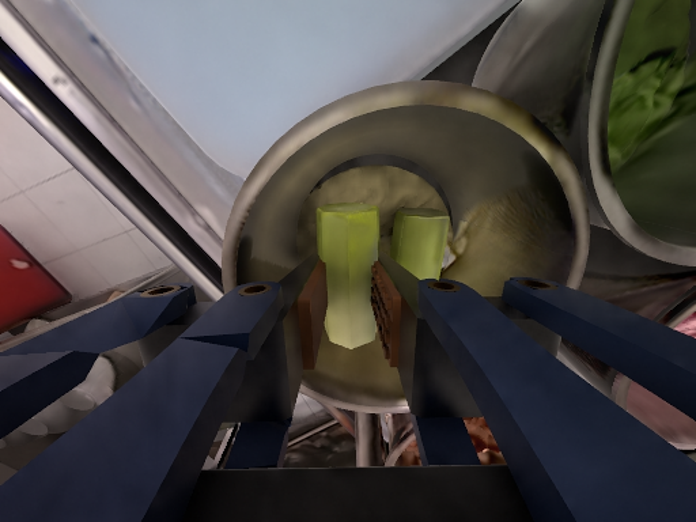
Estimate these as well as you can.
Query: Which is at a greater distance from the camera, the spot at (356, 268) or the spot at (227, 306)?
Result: spot at (356, 268)
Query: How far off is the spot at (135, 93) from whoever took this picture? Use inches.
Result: 4.7
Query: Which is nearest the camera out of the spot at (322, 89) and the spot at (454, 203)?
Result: spot at (322, 89)
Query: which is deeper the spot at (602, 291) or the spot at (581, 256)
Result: spot at (602, 291)
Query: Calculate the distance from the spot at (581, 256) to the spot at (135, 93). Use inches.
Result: 9.0
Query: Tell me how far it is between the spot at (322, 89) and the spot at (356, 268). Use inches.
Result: 3.3
